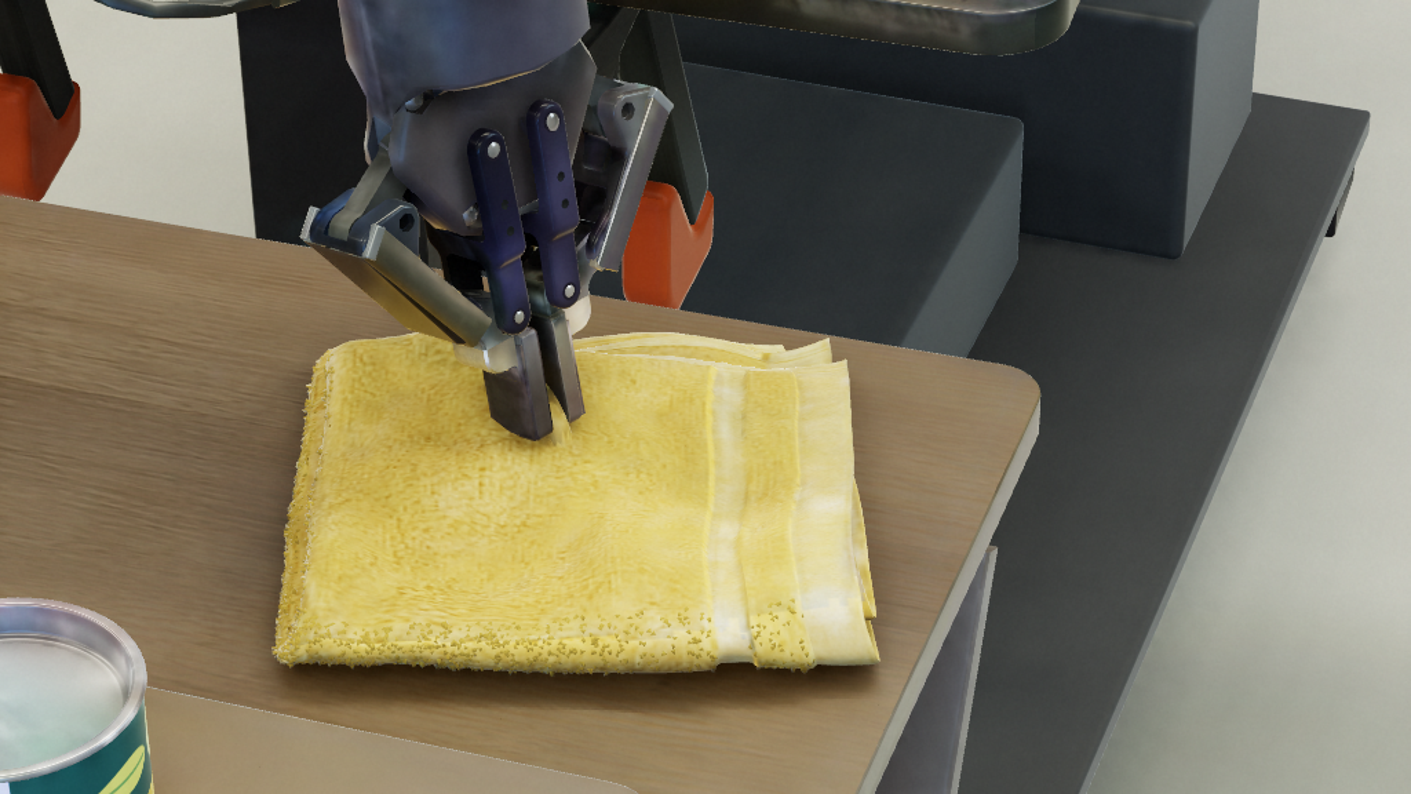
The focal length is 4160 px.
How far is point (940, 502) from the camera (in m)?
1.324
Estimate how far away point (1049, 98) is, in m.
2.434
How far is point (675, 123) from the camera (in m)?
1.607
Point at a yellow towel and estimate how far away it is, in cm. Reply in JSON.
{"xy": [732, 517], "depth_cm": 128.3}
